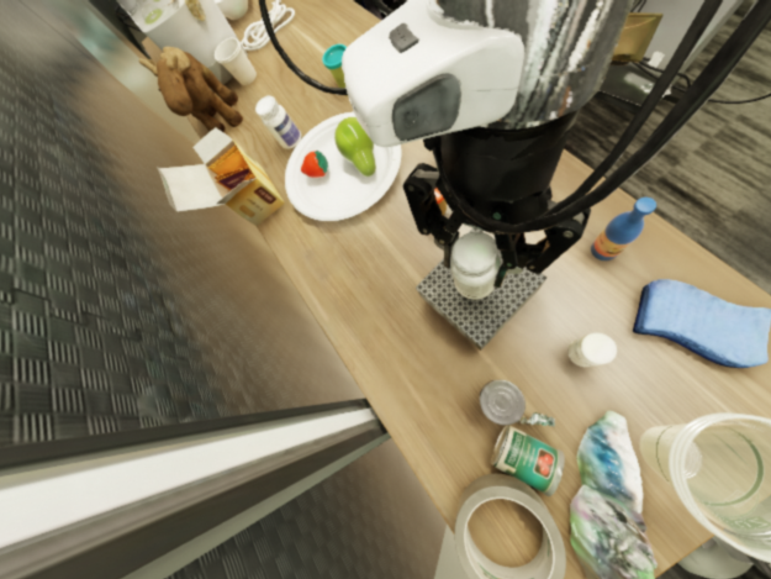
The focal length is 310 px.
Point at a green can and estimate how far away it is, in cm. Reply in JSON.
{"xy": [517, 456], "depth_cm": 32.7}
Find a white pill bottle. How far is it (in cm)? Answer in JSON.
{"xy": [481, 285], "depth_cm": 29.2}
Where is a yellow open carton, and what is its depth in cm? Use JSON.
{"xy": [201, 180], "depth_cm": 52.0}
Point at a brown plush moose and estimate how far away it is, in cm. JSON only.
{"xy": [177, 80], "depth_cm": 51.3}
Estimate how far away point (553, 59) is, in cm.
12.0
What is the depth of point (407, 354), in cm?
43.6
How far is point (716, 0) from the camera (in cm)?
9.4
